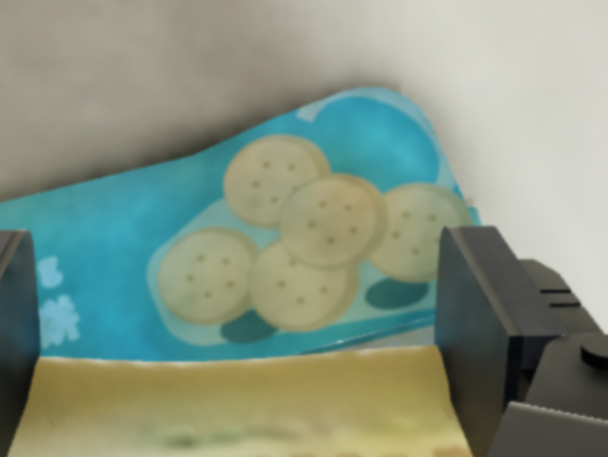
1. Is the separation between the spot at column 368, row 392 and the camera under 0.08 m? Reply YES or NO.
NO
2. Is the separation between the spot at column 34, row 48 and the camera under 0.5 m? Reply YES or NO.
YES
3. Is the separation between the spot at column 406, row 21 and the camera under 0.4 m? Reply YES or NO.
YES
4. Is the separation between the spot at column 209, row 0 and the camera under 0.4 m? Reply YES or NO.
YES
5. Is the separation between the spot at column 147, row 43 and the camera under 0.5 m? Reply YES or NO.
YES
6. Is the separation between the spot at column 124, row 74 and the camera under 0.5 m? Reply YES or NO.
YES
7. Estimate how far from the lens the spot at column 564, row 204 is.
0.224 m
